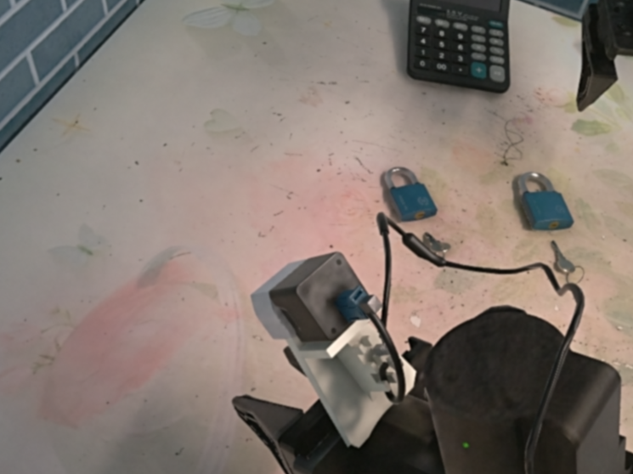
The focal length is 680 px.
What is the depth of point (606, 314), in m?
0.649
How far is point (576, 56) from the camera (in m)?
0.860
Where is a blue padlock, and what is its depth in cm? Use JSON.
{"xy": [553, 210], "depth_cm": 68.4}
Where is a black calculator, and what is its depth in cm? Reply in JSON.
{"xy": [466, 40], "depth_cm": 79.2}
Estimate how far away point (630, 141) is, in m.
0.792
